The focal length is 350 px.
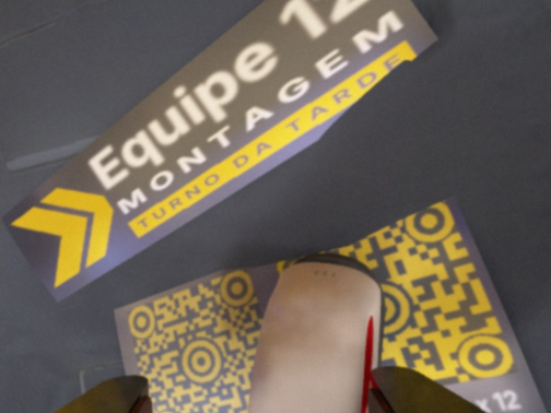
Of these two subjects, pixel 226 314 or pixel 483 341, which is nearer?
pixel 483 341

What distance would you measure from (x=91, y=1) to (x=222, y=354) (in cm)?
25.6

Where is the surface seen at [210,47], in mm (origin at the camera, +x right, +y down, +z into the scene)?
(-41, -99, 219)

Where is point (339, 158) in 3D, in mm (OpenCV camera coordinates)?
(36, -27, 202)

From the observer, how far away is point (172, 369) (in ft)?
0.753

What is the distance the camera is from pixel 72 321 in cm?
25.8

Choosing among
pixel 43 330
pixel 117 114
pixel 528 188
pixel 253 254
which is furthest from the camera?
pixel 43 330

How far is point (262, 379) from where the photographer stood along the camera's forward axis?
0.426 feet

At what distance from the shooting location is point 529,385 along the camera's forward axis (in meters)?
0.179

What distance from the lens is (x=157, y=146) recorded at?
0.230m

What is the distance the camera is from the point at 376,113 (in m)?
0.195

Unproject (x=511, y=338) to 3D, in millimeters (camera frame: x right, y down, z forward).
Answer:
(117, 66, 179)

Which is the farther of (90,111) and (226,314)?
(90,111)

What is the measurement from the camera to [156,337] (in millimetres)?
233

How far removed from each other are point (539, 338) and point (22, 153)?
0.355 meters

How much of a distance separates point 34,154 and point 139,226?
0.109 m

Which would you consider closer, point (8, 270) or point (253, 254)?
point (253, 254)

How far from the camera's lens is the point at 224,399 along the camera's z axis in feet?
0.725

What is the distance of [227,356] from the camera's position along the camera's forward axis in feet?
0.720

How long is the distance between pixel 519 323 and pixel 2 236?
35.4cm

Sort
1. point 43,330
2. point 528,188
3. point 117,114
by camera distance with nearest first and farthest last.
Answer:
point 528,188 < point 117,114 < point 43,330

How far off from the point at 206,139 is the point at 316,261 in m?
0.101

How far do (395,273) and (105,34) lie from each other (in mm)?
245
